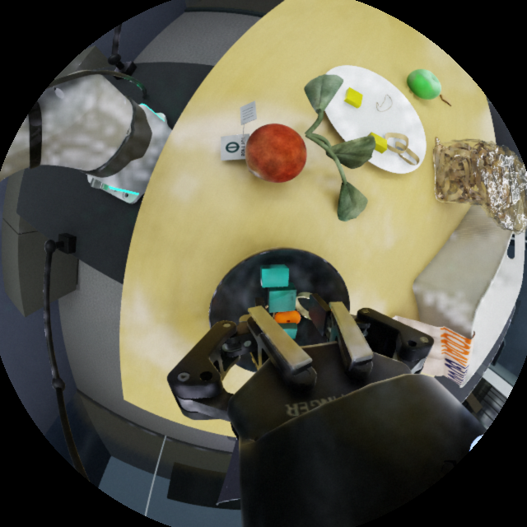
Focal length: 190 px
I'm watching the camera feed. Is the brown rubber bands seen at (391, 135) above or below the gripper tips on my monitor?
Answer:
above
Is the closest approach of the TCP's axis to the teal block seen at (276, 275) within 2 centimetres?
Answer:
yes
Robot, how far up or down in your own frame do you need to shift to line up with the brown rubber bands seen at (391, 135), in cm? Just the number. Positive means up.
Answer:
+24.1
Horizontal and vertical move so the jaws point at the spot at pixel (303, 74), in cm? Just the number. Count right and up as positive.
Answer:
+5.3, +33.5
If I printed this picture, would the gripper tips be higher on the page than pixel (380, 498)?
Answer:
yes
